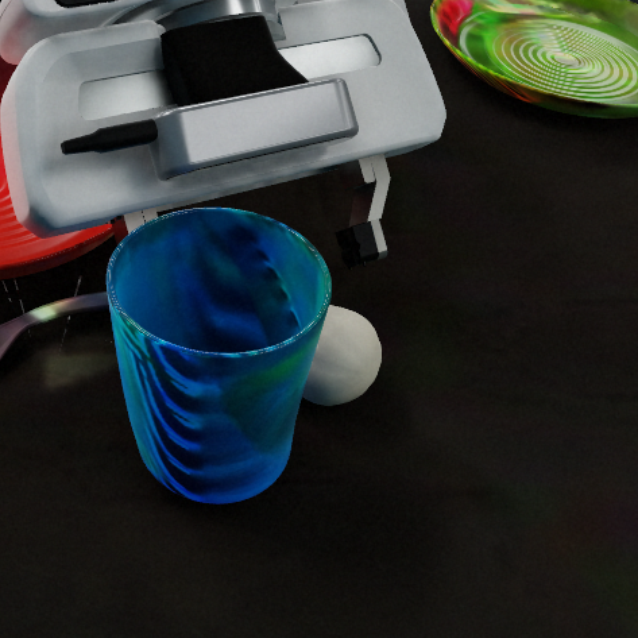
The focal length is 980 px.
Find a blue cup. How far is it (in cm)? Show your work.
Pixel: (219, 351)
Endpoints: (165, 486), (238, 209)
Apparent size = √((238 − 165)² + (486 − 209)²) = 286 px
Physical size ≈ 10.2 cm
Depth = focal length × physical size ÷ apparent size = 980 × 10.2 ÷ 286 = 35.0 cm
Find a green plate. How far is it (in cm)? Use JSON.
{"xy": [537, 60], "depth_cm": 66.2}
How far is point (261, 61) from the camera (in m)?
0.40
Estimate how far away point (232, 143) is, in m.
0.38
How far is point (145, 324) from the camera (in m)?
0.36
